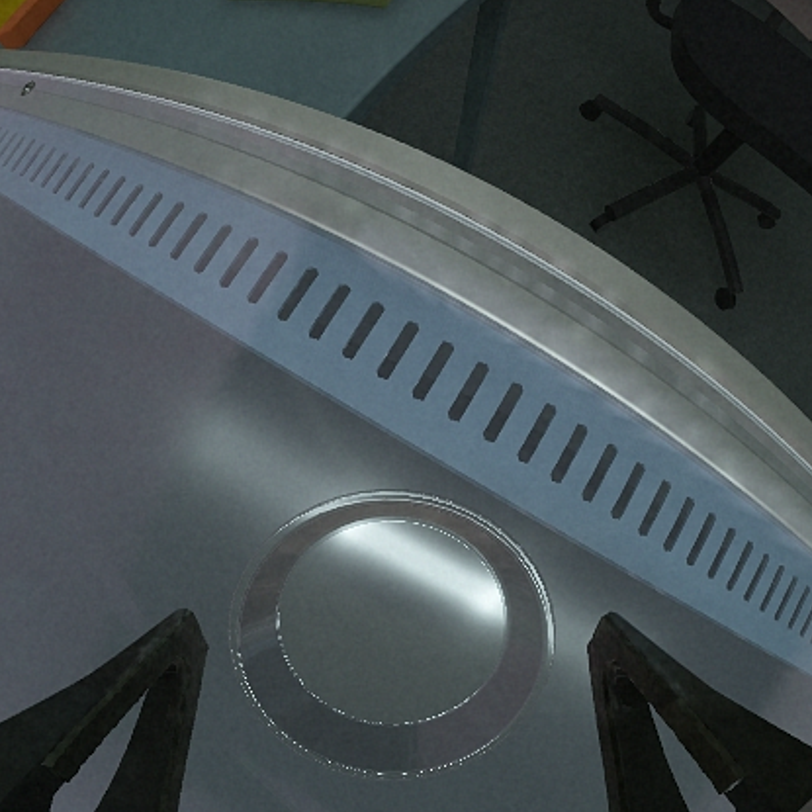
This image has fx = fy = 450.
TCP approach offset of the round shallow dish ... 0.6 centimeters
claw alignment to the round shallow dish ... left by 1.5 centimeters and down by 1.5 centimeters
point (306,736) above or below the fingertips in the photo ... below
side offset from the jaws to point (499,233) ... right by 2.8 centimeters
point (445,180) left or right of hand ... right
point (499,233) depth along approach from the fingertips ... 6.8 centimeters
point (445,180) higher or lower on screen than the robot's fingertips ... higher
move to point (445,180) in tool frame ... right by 1.2 centimeters, up by 10.0 centimeters and forward by 7.5 centimeters
